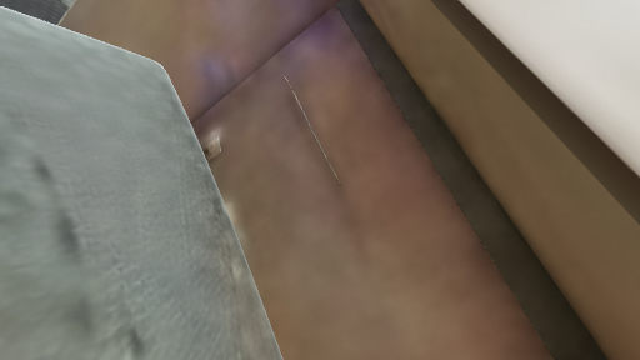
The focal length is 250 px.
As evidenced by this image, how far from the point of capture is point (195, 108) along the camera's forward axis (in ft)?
3.242

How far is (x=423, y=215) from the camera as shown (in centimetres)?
52.7

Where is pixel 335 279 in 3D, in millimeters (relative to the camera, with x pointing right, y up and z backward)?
(37, -232, -583)

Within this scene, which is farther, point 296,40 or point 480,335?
point 296,40

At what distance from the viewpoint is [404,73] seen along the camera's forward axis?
61.0cm

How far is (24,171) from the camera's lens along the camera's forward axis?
0.420 feet

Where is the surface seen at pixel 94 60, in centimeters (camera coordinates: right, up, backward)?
(-19.4, 10.3, -21.4)

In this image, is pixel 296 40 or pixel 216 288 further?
pixel 296 40

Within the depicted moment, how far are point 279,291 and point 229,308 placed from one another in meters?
0.479

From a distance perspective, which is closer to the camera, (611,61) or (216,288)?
(611,61)

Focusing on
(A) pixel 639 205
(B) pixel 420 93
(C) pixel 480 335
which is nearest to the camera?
(A) pixel 639 205

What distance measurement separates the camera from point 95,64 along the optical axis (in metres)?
0.213

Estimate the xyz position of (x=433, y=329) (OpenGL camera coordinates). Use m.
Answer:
(0.213, -0.281, -0.468)

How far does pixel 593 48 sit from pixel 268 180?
722mm

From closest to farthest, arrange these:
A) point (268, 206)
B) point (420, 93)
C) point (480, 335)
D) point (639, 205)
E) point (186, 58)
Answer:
point (639, 205) < point (480, 335) < point (420, 93) < point (268, 206) < point (186, 58)

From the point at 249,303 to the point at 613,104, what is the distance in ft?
0.857

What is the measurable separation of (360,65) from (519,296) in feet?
2.068

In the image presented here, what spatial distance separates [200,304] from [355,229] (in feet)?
1.456

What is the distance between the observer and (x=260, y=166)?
0.793m

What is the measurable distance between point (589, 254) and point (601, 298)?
0.071m

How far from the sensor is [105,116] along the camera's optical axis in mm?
187

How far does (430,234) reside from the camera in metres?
0.511

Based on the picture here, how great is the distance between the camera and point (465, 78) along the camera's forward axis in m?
0.292
